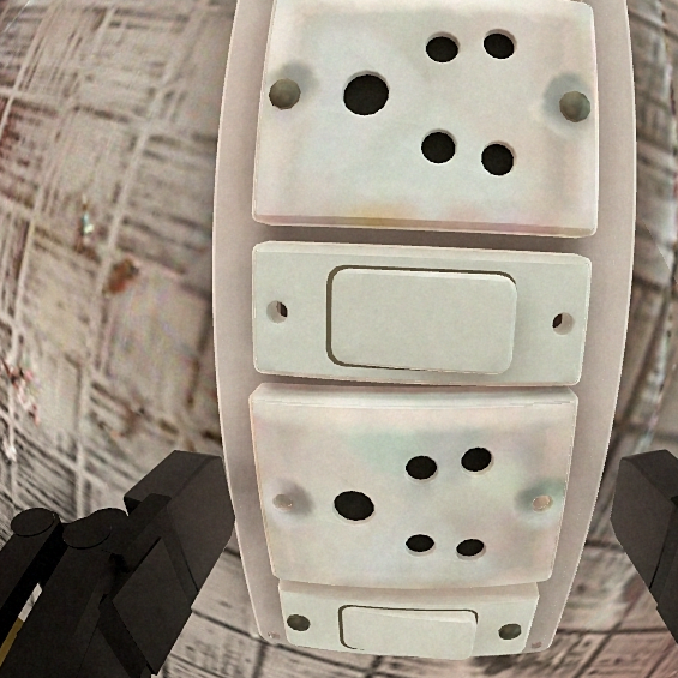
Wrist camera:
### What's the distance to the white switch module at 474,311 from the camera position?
2.5 in.

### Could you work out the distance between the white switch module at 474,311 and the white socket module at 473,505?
1.4 in.

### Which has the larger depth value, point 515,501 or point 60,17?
Point 60,17.

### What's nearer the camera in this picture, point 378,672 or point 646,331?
Point 646,331.

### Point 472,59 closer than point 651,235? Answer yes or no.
Yes.

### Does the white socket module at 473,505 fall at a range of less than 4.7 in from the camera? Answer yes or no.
Yes.

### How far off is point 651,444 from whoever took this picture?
3.4 in.

